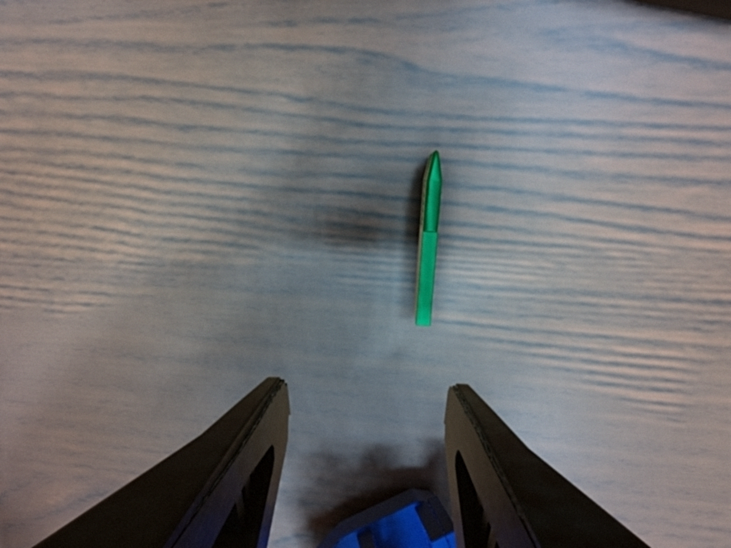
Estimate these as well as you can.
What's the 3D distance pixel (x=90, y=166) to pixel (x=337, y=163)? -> My estimate is 0.081 meters.
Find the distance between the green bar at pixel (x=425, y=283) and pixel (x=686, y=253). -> It comes to 0.082 meters.
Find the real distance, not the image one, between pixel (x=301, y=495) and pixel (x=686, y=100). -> They're about 0.178 meters apart.
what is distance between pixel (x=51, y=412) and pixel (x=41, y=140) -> Best guess: 0.099 meters.
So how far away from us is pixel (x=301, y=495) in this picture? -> Maybe 0.167 meters.
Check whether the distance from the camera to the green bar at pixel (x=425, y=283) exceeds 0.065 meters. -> yep
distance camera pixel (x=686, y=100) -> 0.127 meters, roughly.
